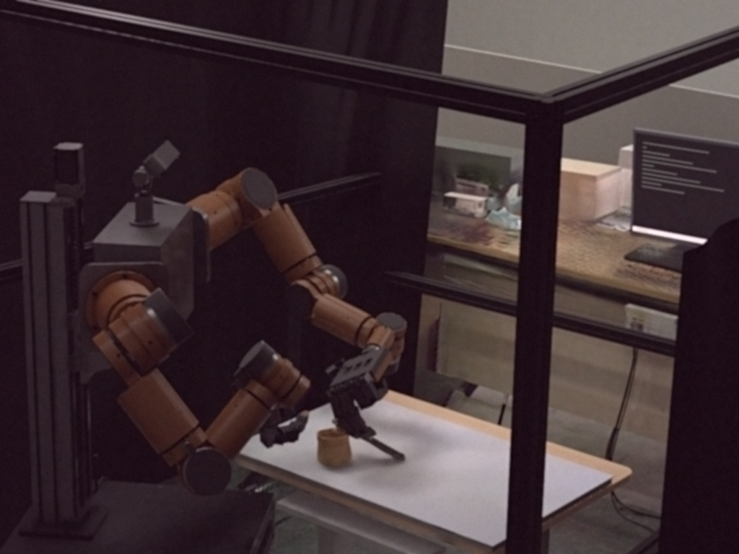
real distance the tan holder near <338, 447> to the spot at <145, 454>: 1.35 m
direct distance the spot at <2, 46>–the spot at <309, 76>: 2.02 m
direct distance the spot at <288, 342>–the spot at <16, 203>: 1.30 m
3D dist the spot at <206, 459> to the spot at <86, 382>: 0.82 m
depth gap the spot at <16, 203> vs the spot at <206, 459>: 1.11 m
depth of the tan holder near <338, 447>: 4.47 m
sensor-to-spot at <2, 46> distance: 4.75 m
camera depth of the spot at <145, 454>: 5.66 m
